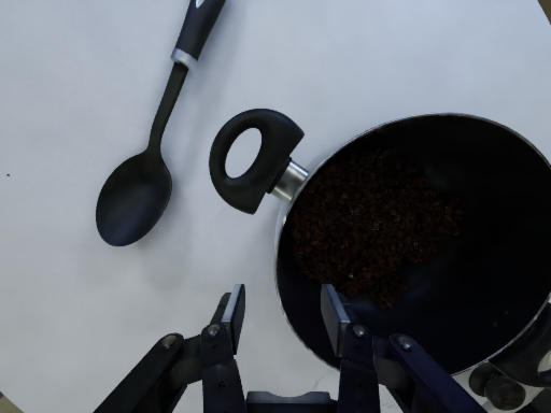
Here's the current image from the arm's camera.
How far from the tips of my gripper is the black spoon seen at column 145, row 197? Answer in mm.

215 millimeters

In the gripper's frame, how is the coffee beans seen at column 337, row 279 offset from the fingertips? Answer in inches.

right by 3.2 inches, then down by 2.5 inches, then forward by 4.9 inches

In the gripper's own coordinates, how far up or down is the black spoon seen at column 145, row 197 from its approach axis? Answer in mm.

up by 50 millimeters

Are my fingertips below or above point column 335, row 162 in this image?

below

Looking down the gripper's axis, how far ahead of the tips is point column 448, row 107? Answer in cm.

13.3 centimeters

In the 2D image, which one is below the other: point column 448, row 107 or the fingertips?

the fingertips

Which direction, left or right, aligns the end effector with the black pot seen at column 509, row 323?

right

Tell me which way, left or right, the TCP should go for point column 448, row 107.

right

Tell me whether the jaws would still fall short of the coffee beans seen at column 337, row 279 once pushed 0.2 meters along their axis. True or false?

false

